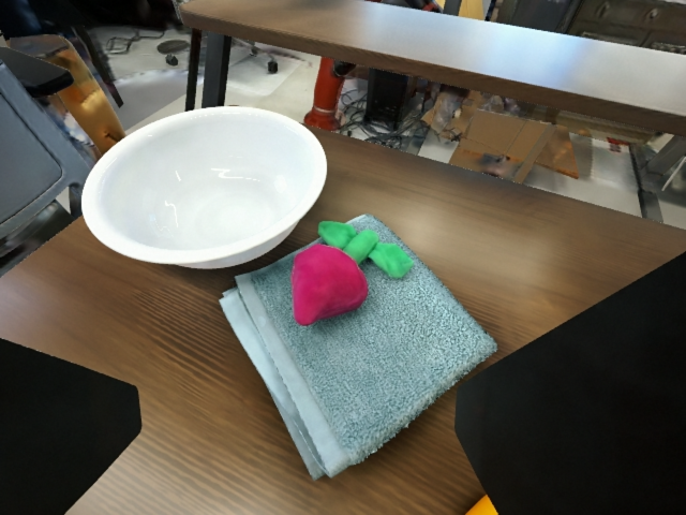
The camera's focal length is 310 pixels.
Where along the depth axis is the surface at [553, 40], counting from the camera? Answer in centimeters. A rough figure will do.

32 cm

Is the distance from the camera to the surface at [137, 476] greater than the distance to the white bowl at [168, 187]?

no

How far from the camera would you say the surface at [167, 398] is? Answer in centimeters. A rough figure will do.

23 cm

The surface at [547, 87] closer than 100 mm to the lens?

no

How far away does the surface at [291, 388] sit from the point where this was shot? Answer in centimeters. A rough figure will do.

21 cm

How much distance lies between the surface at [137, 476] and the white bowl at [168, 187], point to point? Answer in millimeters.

262 mm

